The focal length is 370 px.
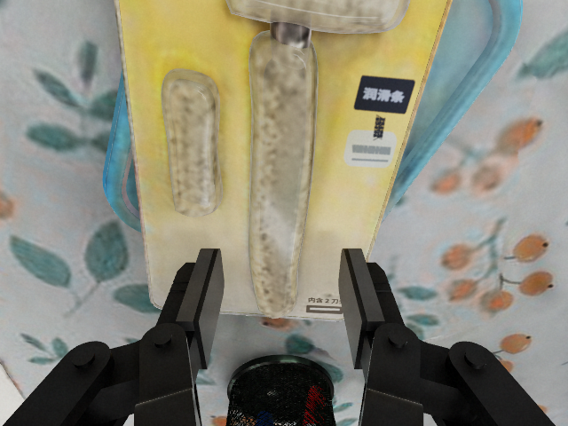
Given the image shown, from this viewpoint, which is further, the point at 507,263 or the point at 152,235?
the point at 507,263

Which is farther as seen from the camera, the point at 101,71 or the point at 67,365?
the point at 101,71

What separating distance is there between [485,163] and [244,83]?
0.460ft

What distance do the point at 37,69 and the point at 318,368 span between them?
9.96 inches

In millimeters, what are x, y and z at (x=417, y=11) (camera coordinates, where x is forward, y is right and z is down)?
(110, 40, -61)

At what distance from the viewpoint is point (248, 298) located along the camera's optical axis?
17.3cm

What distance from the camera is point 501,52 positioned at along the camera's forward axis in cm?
11.8

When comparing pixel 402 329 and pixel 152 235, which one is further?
pixel 152 235

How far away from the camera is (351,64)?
118 mm

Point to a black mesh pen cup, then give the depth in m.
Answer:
[290,383], 0.256 m

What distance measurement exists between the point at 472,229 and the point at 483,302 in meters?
0.064

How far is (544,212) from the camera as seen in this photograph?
20.9 centimetres

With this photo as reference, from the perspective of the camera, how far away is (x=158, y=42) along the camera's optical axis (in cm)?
11.4

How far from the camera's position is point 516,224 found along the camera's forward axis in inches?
8.40

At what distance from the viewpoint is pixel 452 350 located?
95 millimetres

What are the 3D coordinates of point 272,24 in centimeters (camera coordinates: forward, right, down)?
(10.4, -0.3, -5.4)

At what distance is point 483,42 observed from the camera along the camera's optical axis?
0.120 m

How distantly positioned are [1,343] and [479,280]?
338 mm
